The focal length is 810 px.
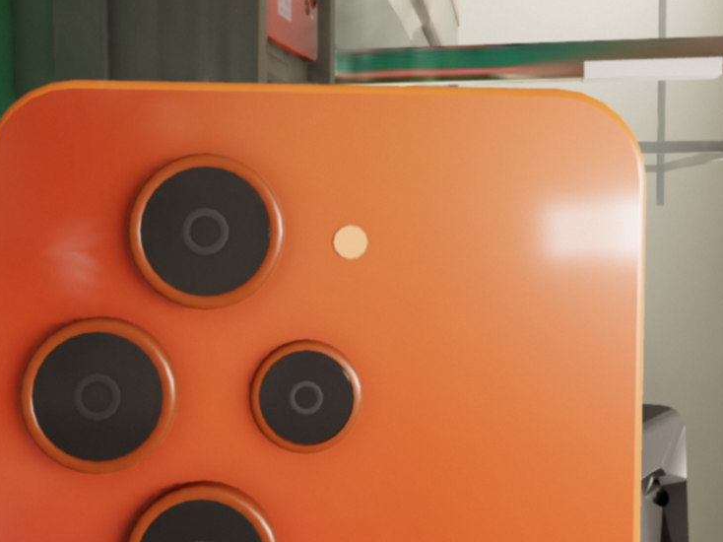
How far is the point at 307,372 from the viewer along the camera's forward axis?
0.094 m

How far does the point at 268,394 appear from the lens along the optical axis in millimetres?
94

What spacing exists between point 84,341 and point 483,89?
5.4 cm

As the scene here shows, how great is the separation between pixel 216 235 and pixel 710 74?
1226 millimetres

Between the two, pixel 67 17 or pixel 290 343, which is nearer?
pixel 290 343

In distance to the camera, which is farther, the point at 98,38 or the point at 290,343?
the point at 98,38

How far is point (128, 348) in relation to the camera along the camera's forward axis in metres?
0.093

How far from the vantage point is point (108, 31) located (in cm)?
50.4

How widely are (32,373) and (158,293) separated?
0.055 ft

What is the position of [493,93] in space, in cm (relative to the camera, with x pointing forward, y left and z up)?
(9.4, -1.5, 2.1)

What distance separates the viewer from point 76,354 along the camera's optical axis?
0.092 metres

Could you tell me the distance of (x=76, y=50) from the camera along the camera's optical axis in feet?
1.638

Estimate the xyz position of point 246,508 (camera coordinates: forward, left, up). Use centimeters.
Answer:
(9.4, 1.3, -2.7)

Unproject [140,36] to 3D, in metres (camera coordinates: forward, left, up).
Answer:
(0.501, 0.139, 0.147)

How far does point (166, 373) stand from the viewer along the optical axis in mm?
93

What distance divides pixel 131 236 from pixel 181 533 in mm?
34

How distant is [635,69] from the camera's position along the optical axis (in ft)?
3.878

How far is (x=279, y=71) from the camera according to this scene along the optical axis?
53.4 centimetres

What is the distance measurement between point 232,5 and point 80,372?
1.433 feet

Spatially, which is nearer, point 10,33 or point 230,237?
point 230,237

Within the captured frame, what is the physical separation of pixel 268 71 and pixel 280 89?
0.433 meters
